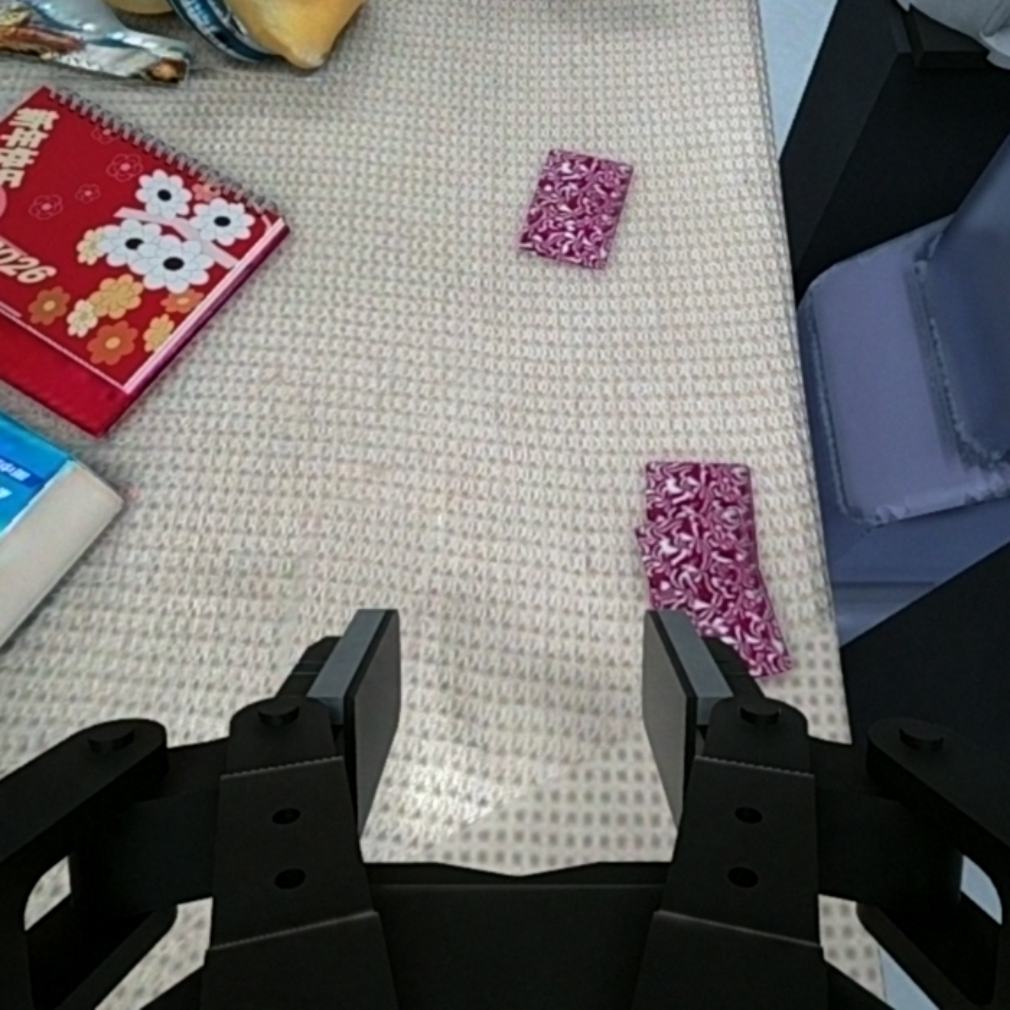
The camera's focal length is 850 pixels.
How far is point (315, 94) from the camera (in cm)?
58.1
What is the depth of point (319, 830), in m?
0.08
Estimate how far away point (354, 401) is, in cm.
47.8
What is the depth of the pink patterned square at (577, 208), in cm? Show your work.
Real size ≈ 5.7 cm
Edges: (534, 195), (618, 220)
Size in the image = √((618 − 534)² + (220 − 195)²) = 88 px
Distance = focal length × real size / size in the image = 850 × 5.7 / 88 = 55.1 cm
